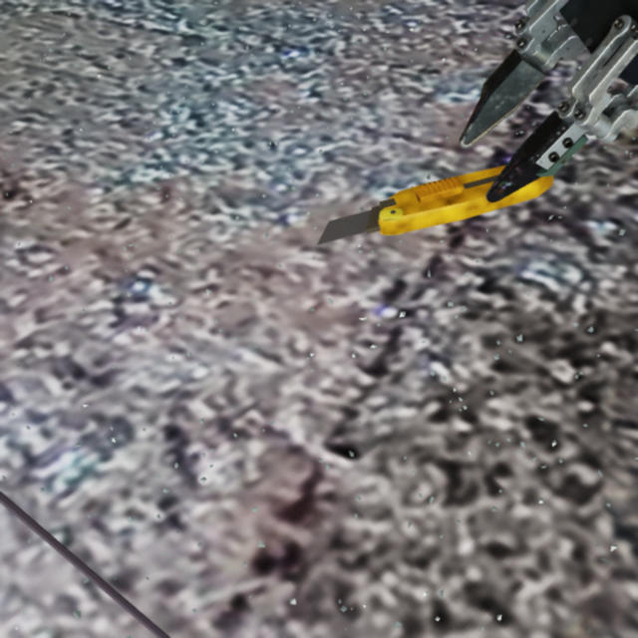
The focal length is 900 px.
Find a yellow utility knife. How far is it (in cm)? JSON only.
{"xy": [391, 219], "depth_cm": 50.6}
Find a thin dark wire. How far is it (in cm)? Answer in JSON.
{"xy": [8, 504], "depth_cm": 42.6}
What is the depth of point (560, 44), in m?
0.492
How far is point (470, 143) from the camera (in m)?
0.525
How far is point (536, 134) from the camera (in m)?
0.463
